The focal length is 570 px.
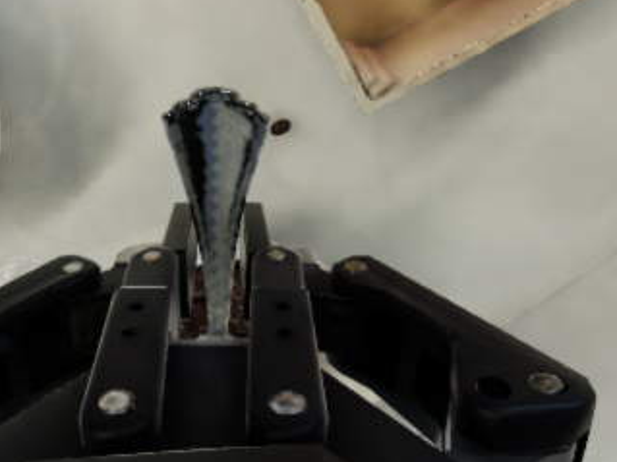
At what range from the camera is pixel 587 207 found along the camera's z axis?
1.139 feet

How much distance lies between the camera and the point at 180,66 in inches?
10.69

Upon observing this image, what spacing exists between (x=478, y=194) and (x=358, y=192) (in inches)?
2.64

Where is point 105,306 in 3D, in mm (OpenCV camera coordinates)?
(-48, 18, 129)

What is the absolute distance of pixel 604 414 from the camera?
1.033 feet

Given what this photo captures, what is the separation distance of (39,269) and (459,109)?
23.7 centimetres

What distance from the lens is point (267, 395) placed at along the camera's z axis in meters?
0.088

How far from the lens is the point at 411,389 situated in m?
0.126

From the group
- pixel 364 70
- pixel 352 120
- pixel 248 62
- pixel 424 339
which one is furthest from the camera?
pixel 352 120

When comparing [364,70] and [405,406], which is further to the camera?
[364,70]

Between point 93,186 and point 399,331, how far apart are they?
219mm

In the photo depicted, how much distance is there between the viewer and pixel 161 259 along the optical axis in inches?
5.30

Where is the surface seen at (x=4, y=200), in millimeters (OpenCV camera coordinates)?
(-170, -17, 297)

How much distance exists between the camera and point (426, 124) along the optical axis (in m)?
0.306

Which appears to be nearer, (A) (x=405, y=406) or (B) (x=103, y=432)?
(B) (x=103, y=432)

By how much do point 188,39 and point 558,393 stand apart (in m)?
0.224

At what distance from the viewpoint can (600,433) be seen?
31.1 centimetres

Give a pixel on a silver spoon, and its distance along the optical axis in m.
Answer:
(236,134), 0.132 m
